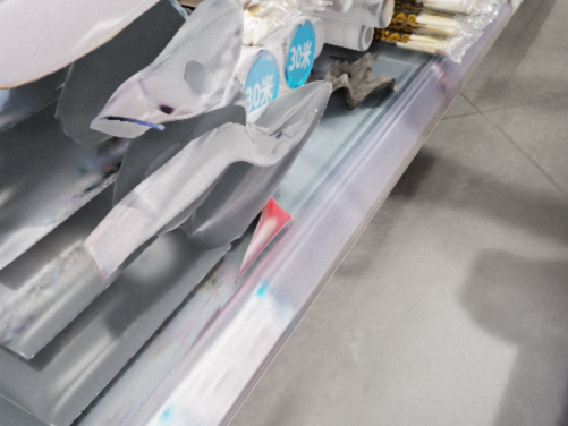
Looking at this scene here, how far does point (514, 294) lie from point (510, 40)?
1.957 ft

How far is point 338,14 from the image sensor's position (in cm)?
62.3

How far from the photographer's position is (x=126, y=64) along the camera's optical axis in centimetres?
26.4

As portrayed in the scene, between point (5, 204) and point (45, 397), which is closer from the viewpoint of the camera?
point (5, 204)

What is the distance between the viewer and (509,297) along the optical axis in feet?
2.021

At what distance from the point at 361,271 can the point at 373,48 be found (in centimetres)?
23.5

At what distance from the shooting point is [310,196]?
472 millimetres

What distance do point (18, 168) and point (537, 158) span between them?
0.670 meters

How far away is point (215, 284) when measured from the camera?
1.329 ft

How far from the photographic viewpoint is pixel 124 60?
0.867ft

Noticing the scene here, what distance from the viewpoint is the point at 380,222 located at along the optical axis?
2.325 feet

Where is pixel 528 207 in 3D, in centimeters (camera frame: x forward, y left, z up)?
(72.0, -28.2, 0.6)

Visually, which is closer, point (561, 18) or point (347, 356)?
point (347, 356)

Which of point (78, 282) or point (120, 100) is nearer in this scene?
point (120, 100)

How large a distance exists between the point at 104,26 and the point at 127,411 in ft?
0.707

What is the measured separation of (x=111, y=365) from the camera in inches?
12.96

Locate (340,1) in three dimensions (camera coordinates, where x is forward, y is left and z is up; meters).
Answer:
(0.584, -0.052, 0.195)
